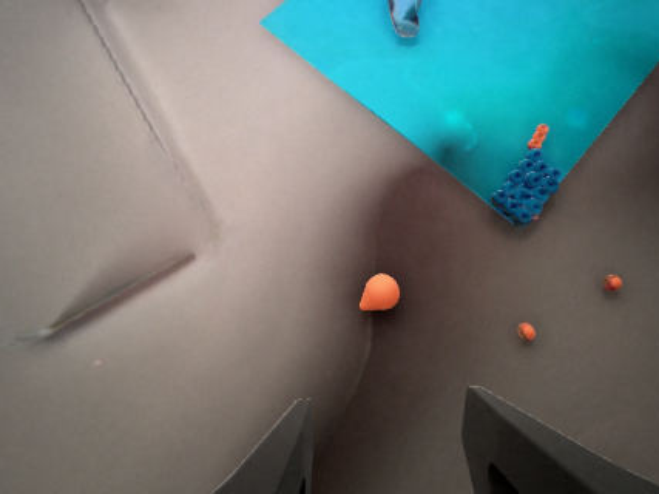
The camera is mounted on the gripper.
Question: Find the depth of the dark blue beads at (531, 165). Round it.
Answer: That's 15 cm.

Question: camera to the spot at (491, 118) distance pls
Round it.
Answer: Its depth is about 16 cm.

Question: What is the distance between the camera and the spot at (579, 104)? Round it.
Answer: Close to 16 cm.

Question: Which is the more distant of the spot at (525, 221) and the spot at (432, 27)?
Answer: The spot at (432, 27) is further away.

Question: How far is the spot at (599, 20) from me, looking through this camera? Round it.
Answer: 17 cm, roughly.

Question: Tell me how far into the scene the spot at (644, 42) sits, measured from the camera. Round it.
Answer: Roughly 16 cm.

